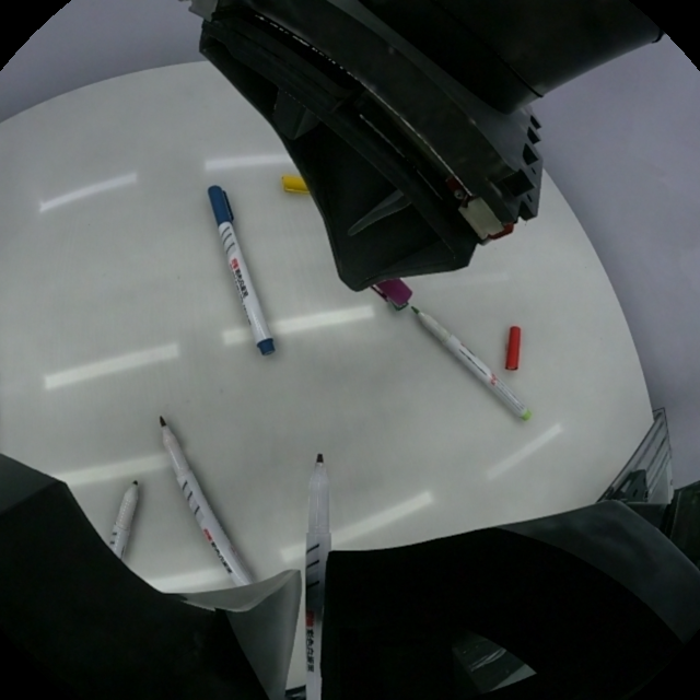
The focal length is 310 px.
lens-to-blue pen cap at pixel x=222, y=200 distance: 0.196 m
camera proximity the red pen cap at pixel x=511, y=345 vs point x=660, y=432: The red pen cap at pixel x=511, y=345
point x=101, y=125 behind point x=427, y=230 (depth): 0.106 m
measured depth of point x=636, y=420: 0.299 m
distance the red pen cap at pixel x=511, y=345 to point x=660, y=432: 0.417 m
